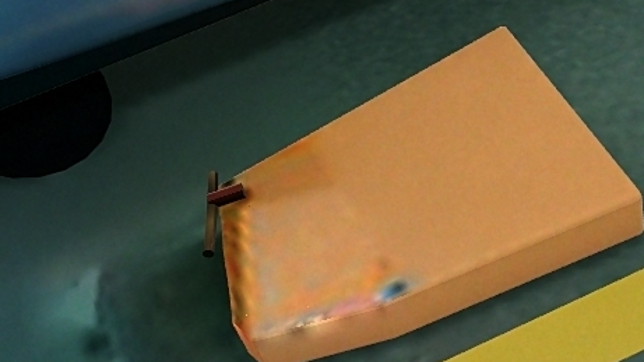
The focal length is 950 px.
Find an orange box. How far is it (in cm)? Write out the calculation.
Pixel: (341, 224)
Opposite edges: (227, 281), (584, 124)
Size in the image = sqrt((584 - 227)**2 + (281 - 124)**2) = 390 px
True size ~ 22.9 cm
Depth = focal length * true size / size in the image = 950 * 22.9 / 390 = 55.8 cm
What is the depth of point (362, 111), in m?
0.63
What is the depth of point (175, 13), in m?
0.60
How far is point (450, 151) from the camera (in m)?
0.58
